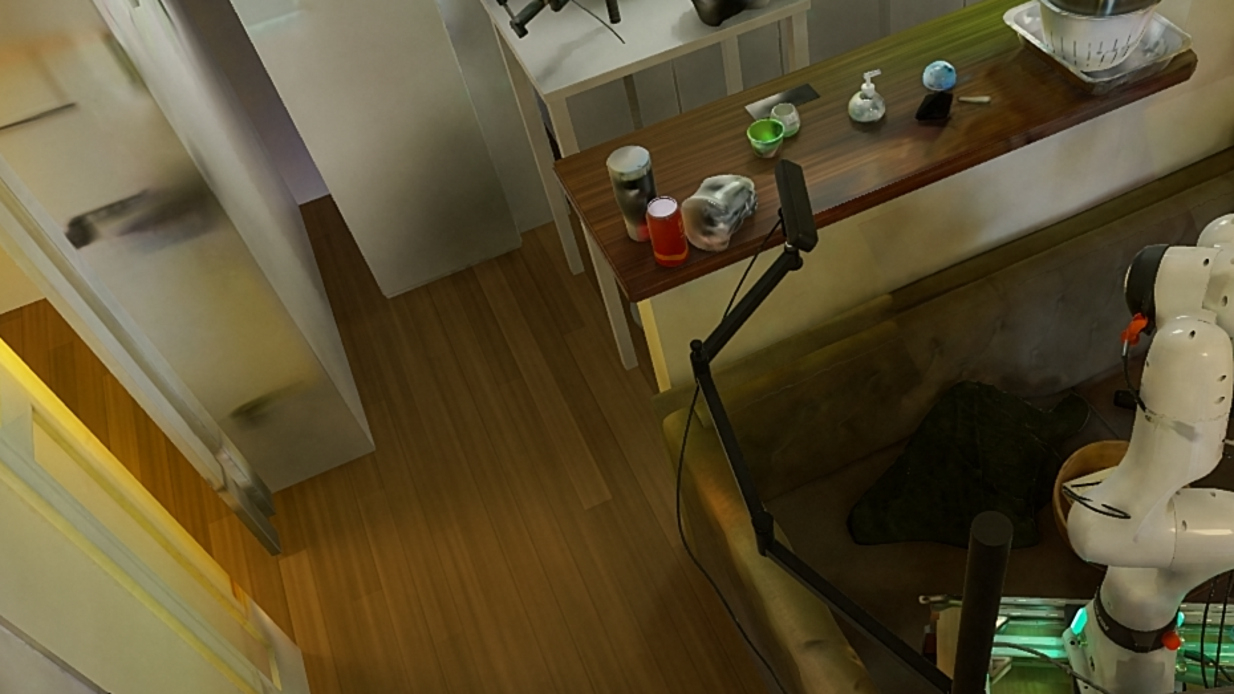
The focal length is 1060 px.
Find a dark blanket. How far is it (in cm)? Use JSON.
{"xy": [1015, 465], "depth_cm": 232.6}
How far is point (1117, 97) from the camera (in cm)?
215.2
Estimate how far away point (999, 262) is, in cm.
239.9
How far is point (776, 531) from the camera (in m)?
2.009
